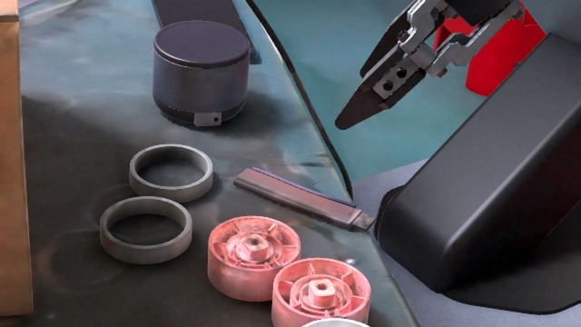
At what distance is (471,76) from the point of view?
2283mm

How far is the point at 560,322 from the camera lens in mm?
1087

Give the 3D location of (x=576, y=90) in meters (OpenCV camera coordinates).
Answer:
(0.339, -0.086, 1.137)

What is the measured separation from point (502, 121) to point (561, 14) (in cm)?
14.3

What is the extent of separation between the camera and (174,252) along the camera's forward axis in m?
0.59

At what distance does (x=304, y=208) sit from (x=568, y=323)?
1.841ft

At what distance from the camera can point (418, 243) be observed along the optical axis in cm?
113.7

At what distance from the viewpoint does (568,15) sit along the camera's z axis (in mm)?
1105

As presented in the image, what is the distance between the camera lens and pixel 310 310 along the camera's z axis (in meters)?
0.53

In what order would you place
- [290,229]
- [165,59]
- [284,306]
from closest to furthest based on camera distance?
[284,306] → [290,229] → [165,59]

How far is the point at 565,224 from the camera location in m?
1.26

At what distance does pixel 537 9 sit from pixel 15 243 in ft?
2.71

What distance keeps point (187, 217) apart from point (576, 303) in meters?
0.66

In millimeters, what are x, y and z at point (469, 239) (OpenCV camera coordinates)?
(206, 87, 1108)

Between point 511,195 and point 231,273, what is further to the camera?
point 511,195

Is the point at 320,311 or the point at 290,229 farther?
the point at 290,229

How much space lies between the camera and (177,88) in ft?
2.33
